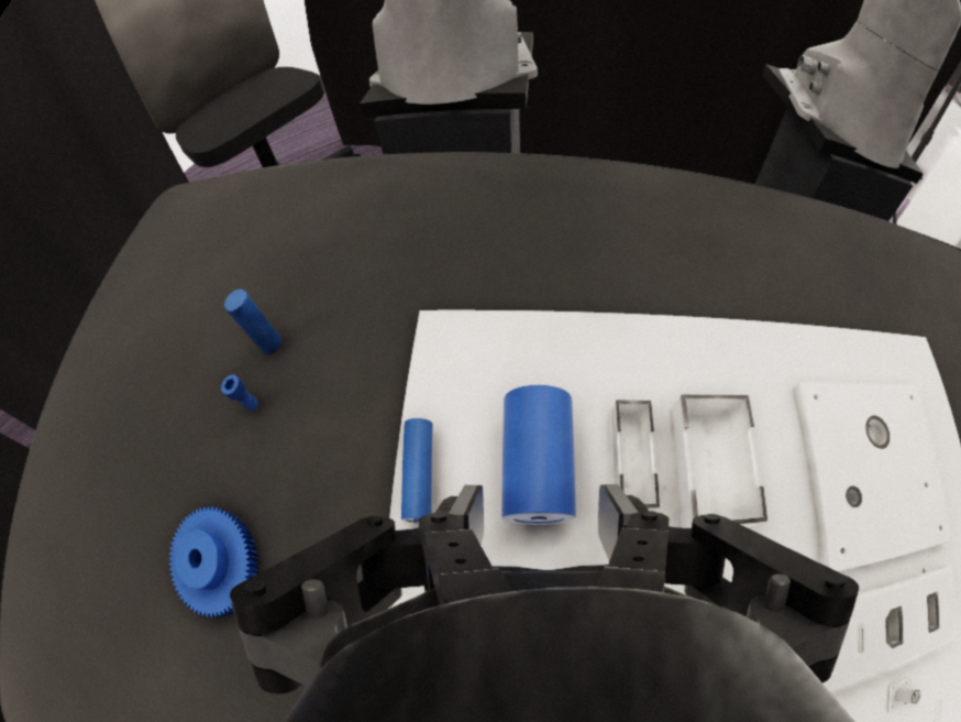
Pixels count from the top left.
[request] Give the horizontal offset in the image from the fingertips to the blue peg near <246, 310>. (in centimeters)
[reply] 16.6 cm to the left or so.
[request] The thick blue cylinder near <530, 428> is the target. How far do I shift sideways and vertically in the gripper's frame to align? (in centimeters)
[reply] Move the gripper 0.4 cm to the left and 2.9 cm up.
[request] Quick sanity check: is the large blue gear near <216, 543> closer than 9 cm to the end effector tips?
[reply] no
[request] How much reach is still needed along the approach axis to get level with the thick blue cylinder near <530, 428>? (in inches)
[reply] I'd say 1.0 in.
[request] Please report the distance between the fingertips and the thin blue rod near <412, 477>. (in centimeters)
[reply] Estimated at 6.8 cm.
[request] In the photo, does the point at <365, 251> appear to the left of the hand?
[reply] yes
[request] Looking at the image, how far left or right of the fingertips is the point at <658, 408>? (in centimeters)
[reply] Probably 6.4 cm to the right.
